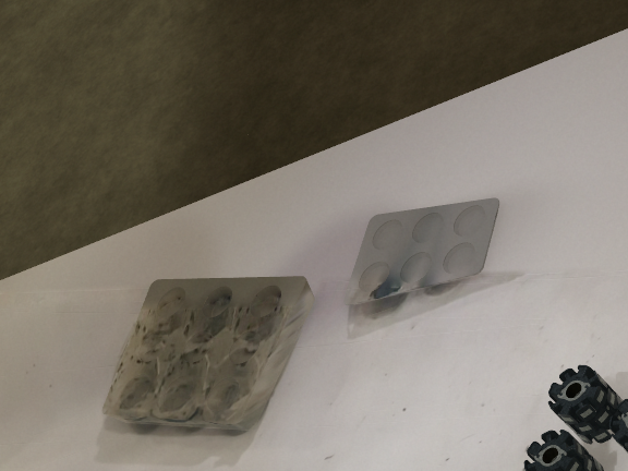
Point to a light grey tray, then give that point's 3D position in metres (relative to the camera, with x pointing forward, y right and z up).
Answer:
(410,246), at (3.320, 0.152, -0.018)

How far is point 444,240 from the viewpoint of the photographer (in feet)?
10.759

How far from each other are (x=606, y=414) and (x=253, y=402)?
0.682 metres

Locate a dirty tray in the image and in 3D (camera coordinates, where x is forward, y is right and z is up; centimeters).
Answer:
[227, 364], at (337.7, -13.9, -20.7)

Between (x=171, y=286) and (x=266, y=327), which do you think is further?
(x=171, y=286)

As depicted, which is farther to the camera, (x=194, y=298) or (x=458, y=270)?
(x=194, y=298)

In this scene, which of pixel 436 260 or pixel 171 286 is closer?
pixel 436 260

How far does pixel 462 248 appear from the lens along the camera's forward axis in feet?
10.672

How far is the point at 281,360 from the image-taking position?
131.94 inches

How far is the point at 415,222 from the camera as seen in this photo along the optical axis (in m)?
3.347

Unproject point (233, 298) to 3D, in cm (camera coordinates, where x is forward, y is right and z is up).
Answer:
(347.1, -13.2, -10.3)

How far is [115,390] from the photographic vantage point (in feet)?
11.545

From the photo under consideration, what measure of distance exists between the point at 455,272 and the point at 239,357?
0.404 m

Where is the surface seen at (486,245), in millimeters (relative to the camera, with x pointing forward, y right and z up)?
(3211, 263, -16)

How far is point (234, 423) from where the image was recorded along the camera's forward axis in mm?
3289

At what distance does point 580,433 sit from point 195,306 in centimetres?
88.6

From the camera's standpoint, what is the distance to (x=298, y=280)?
339.5 centimetres

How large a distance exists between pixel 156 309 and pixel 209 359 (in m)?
0.212

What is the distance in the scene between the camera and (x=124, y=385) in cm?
351.1
